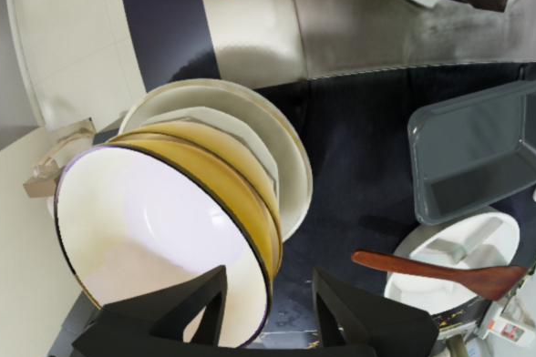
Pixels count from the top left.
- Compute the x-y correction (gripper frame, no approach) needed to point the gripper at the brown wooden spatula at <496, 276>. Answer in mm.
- Aligning the claw with the brown wooden spatula at <496, 276> in the gripper frame takes 304 millimetres right and 130 millimetres down.
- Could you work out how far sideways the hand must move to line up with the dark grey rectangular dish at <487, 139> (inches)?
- My estimate is 9 inches right.
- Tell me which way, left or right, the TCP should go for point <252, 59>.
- Looks like left.
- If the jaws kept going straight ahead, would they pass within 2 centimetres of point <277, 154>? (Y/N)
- N.
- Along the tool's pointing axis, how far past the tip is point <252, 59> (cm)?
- 10 centimetres along the approach axis.
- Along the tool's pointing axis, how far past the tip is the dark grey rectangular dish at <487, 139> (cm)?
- Around 11 centimetres to go.
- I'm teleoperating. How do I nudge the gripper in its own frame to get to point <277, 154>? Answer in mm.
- Measured from the fingertips in the gripper frame, point <277, 154> lies 4 millimetres right, 41 millimetres up and 118 millimetres forward.
